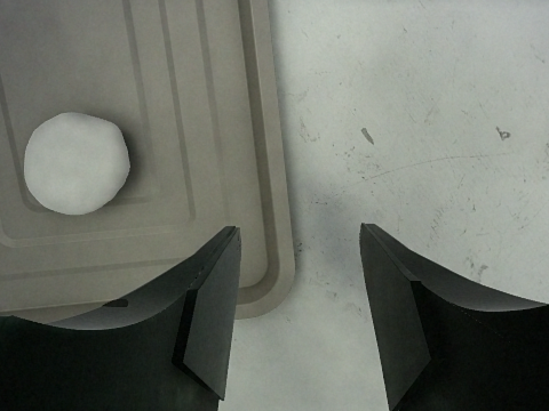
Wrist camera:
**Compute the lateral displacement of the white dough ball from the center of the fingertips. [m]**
The side-to-side move that centers the gripper on the white dough ball is 0.120 m left.

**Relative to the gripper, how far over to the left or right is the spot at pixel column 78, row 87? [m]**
Measured sideways from the fingers, the position of the spot at pixel column 78, row 87 is 0.136 m left.

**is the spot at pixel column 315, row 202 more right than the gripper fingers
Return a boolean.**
True

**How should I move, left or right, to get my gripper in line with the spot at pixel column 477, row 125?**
To center on the spot at pixel column 477, row 125, the arm must translate right.

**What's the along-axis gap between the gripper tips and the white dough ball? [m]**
To be level with the white dough ball, the gripper must still advance 0.060 m.

